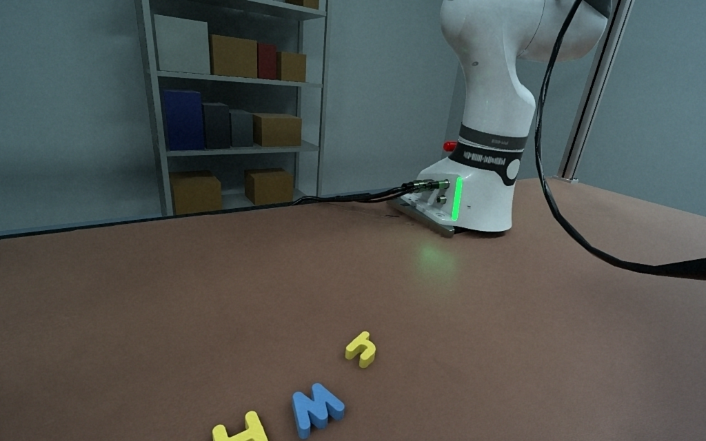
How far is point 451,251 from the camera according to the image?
555 millimetres

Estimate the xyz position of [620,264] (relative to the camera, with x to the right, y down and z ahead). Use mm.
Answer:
(147, 24, 191)

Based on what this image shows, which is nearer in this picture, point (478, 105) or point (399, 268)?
point (399, 268)

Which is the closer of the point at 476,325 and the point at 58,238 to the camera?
the point at 476,325

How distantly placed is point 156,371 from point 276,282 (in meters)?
0.163

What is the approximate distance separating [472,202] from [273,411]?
0.462m

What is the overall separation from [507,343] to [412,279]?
0.139m

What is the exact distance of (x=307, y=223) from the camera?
60.7 centimetres

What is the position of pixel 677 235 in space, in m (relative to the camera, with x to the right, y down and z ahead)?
(0.670, 0.031, 0.720)

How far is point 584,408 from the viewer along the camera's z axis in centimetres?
29.4

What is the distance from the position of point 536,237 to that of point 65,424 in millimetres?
679

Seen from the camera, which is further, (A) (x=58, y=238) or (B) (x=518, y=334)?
(A) (x=58, y=238)

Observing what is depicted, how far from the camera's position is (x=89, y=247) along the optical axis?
1.531 ft

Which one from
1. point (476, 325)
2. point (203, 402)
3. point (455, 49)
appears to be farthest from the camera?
point (455, 49)

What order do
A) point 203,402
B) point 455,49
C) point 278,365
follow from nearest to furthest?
1. point 203,402
2. point 278,365
3. point 455,49

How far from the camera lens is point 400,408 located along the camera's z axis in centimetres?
27.8

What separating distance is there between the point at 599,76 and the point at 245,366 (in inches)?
46.10

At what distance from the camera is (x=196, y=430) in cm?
24.7

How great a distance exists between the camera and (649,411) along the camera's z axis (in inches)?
11.71

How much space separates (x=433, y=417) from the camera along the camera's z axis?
0.273 meters

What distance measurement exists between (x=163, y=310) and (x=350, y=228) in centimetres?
31.9

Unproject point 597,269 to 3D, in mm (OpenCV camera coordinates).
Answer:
(380, 76, 542)

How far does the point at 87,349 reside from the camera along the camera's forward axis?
1.002 feet
